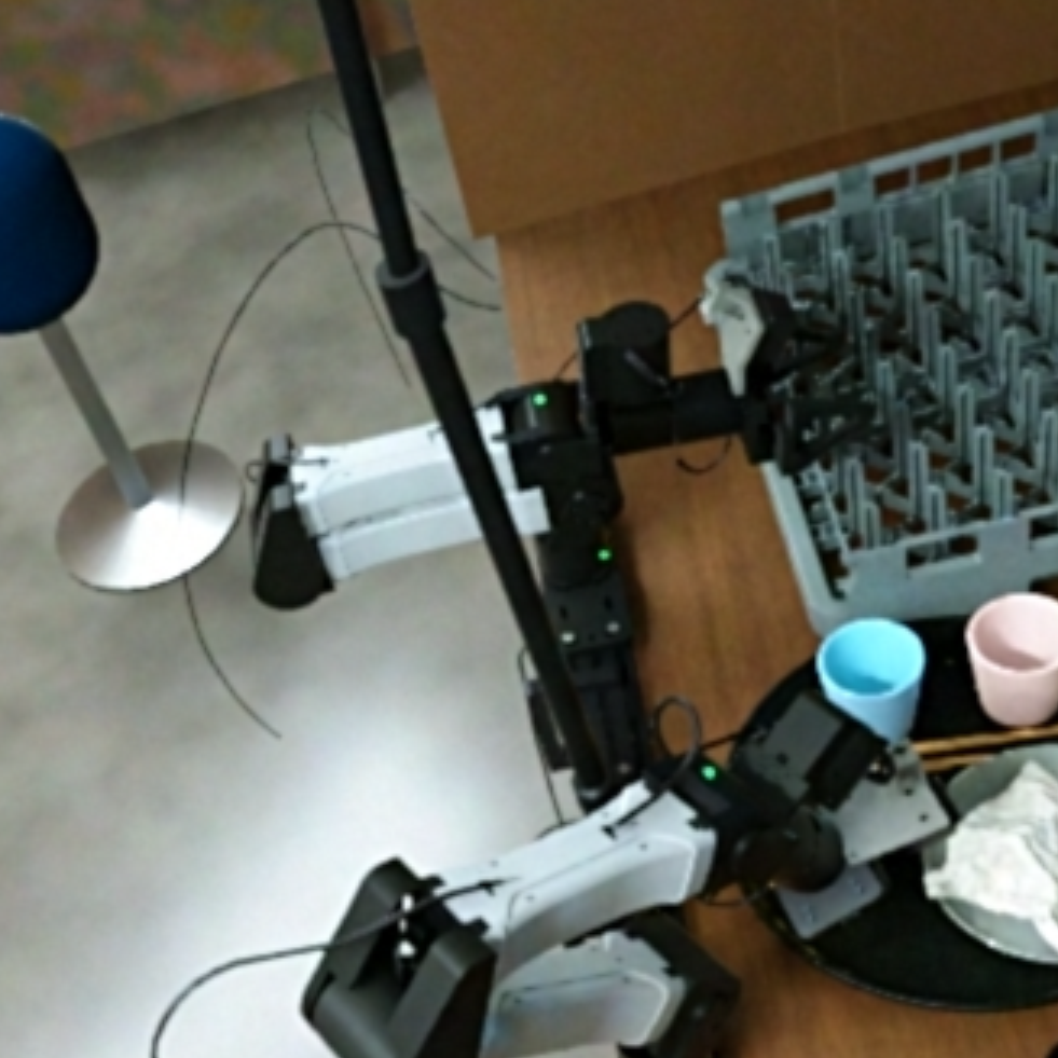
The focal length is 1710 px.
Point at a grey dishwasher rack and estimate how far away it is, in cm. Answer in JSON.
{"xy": [749, 234], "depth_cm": 169.4}
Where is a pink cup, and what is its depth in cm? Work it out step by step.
Location: (1014, 664)
Opposite edges: (996, 719), (1037, 596)
Size in the image = √((1037 − 996)² + (719 − 596)²) = 130 px
True size ≈ 10.0 cm
Depth = focal length × true size ÷ size in the image = 1710 × 10.0 ÷ 130 = 131.5 cm
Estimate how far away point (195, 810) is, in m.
2.507
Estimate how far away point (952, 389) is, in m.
1.517
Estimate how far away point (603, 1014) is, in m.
1.078
